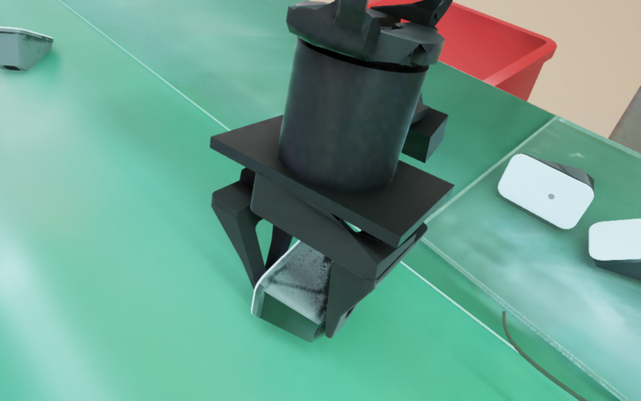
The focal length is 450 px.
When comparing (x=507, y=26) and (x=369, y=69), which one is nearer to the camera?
(x=369, y=69)

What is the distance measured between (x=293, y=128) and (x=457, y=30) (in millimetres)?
1107

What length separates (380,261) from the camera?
18.7cm

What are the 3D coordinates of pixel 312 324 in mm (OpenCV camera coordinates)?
(-5, 69, 251)

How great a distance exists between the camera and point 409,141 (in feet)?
0.909

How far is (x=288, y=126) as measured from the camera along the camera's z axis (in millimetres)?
194

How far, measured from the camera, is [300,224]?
20.3 centimetres

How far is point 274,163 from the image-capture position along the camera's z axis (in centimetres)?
20.2

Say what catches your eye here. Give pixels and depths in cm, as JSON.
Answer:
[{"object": "small grey tapered block", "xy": [21, 44], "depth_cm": 50.6}, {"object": "dark cable", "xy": [564, 388], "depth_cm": 21.7}]

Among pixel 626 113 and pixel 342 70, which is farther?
pixel 626 113

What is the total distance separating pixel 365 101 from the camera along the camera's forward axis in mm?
173

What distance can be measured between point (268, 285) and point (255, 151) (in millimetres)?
82

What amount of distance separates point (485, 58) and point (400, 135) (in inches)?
42.11

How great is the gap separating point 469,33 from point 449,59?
0.296 feet

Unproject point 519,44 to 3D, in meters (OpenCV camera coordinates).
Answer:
(0.468, -0.366, 1.058)

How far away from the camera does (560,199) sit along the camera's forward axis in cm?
37.3

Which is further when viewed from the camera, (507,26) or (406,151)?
(507,26)

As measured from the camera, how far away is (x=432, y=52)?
17.1 cm
